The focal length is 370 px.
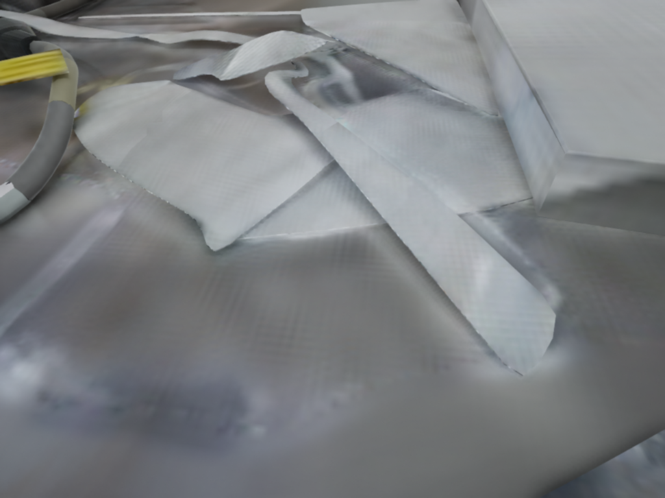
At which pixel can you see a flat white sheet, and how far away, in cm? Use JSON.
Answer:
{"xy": [154, 120], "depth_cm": 12.0}

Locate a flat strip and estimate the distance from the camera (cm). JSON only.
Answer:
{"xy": [528, 314], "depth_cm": 7.5}

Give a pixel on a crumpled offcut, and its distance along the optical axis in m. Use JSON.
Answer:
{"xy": [226, 66], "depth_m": 0.159}

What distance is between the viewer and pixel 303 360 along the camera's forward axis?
0.240 ft

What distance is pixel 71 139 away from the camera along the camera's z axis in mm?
143

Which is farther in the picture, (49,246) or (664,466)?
(49,246)

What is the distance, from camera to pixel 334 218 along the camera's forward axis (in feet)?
0.329

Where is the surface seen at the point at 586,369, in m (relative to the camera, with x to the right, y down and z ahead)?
(0.047, 0.023, 0.069)

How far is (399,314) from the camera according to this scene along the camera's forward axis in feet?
0.261

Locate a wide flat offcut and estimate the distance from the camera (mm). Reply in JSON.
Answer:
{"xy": [400, 38], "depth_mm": 185}

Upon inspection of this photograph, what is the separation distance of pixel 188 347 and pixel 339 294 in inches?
1.33

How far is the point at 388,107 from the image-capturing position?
0.145 meters

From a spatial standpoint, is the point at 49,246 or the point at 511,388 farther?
the point at 49,246

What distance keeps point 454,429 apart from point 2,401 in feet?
0.275

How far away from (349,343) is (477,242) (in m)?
0.038

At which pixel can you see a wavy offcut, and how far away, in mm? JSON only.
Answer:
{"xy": [102, 34], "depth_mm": 235}

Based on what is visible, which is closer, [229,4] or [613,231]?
[613,231]

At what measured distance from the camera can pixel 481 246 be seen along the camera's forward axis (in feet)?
0.280

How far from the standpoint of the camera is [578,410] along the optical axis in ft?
0.210

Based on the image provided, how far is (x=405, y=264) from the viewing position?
0.293 feet

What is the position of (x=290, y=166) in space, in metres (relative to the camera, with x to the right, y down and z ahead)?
(-0.013, -0.025, 0.110)

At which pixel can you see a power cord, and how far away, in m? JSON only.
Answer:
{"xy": [22, 52], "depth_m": 0.196}
